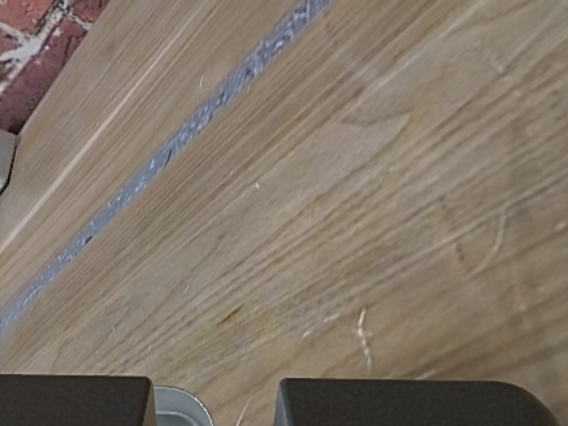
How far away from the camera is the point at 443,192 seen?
23.8 centimetres

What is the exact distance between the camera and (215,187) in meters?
0.37

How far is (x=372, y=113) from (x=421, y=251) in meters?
0.07

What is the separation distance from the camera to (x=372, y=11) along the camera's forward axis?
0.990ft

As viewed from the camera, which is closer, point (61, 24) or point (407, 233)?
point (407, 233)

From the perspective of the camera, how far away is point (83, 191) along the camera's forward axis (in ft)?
1.77

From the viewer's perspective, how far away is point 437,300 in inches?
8.93

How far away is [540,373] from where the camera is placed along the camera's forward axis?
193 millimetres

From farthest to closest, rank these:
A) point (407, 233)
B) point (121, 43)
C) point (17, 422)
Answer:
point (121, 43)
point (407, 233)
point (17, 422)

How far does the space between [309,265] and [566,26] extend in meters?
0.12

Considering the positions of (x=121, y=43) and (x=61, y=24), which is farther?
(x=61, y=24)

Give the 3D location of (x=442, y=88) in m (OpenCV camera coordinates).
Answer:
(0.055, -0.044, 0.254)

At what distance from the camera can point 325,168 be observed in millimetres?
294

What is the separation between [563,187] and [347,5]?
15.1cm

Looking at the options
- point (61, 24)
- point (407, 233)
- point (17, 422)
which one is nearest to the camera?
point (17, 422)

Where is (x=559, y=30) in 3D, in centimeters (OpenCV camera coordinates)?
(8.3, -5.6, 22.1)

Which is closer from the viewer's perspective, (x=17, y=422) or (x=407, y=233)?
(x=17, y=422)

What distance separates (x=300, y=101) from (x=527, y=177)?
0.13 metres

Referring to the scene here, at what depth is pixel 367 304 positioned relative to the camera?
251mm

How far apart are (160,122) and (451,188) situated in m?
0.26

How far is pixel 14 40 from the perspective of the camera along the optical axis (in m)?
0.70

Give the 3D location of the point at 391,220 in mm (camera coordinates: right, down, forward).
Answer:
(38, 2, 254)

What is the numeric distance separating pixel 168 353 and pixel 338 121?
14.7cm
